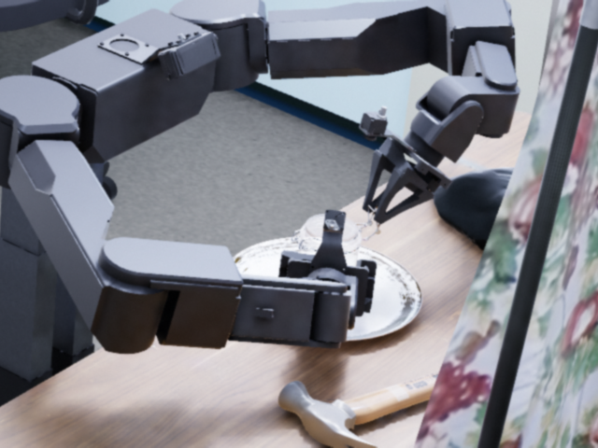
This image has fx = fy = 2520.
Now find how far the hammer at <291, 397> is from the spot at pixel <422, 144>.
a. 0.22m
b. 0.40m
b
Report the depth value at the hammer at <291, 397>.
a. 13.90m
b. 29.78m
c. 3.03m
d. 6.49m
c
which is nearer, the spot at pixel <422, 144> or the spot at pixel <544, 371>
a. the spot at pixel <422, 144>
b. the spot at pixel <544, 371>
b
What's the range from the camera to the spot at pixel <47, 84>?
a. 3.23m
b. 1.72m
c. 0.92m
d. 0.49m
a
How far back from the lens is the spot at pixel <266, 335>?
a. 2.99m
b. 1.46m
a
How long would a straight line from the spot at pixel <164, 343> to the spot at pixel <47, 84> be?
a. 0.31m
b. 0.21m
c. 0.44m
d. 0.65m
c
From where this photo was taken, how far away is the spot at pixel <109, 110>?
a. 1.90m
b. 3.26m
b
